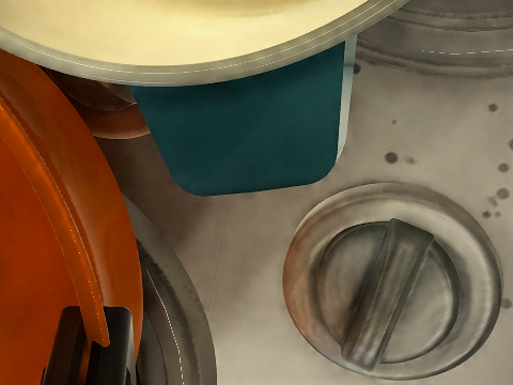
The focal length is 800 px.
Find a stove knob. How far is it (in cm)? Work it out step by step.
Location: (403, 281)
Edges: (365, 222), (411, 360)
Span in the image = √((411 − 365)² + (360 − 222)²) = 145 px
Physical span ≈ 3.6 cm
Distance = focal length × physical span ÷ span in the image = 800 × 3.6 ÷ 145 = 19.9 cm
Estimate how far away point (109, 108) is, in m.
0.201
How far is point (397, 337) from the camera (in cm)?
19.4
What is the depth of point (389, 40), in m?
0.173
